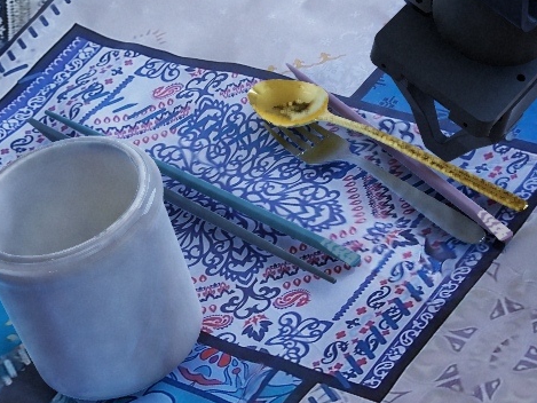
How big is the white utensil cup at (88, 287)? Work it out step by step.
Real span ~ 12.6 cm
Opposite edges: (41, 146), (124, 395)
Span in the image = sqrt((124 - 41)**2 + (395 - 146)**2) = 262 px
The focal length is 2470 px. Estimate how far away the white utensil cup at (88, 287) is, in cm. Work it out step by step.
Distance = focal length * real span / span in the image = 2470 * 12.6 / 262 = 118.8 cm
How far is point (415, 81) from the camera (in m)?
1.078
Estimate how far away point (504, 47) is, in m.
1.071
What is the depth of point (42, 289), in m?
1.135
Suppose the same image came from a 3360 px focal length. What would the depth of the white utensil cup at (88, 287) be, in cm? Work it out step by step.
Distance = focal length * real span / span in the image = 3360 * 12.6 / 262 = 161.6 cm
